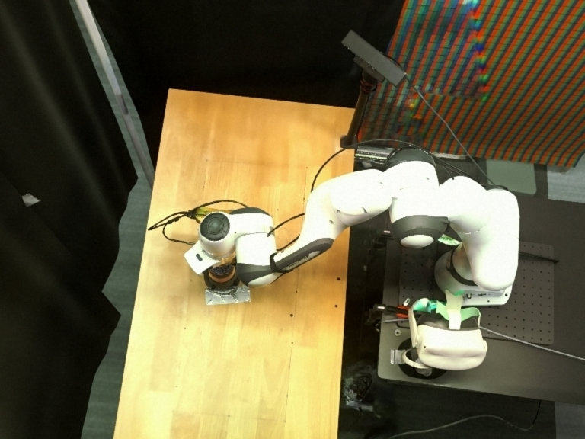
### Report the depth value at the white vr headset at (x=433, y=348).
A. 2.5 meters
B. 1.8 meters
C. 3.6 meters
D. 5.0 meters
B. 1.8 meters

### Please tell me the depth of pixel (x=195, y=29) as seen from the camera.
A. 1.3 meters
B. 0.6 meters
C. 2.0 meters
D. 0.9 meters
C. 2.0 meters

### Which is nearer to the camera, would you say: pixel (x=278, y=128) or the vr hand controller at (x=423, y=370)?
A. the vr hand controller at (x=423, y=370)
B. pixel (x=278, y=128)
A. the vr hand controller at (x=423, y=370)

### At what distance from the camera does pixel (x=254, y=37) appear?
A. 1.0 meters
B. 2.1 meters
B. 2.1 meters

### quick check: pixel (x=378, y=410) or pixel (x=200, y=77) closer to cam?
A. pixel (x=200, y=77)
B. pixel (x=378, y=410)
A. pixel (x=200, y=77)

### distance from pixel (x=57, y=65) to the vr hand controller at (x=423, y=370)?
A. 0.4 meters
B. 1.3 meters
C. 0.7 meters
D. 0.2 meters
B. 1.3 meters

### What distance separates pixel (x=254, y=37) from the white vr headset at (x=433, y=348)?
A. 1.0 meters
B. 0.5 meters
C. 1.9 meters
A. 1.0 meters

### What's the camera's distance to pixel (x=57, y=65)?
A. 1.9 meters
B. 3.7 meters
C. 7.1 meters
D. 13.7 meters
A. 1.9 meters

